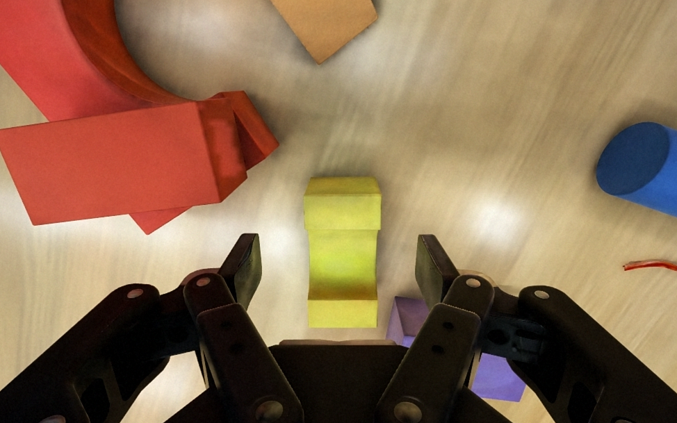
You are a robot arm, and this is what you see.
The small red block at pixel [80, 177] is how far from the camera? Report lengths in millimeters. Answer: 129
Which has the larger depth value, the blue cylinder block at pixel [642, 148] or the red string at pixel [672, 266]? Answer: red string
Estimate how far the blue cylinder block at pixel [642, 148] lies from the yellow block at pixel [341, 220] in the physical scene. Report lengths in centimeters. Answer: 14.9
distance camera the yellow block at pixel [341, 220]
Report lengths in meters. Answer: 0.173
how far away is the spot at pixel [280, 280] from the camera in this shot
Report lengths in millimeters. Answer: 228
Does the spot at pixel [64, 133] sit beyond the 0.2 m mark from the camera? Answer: no
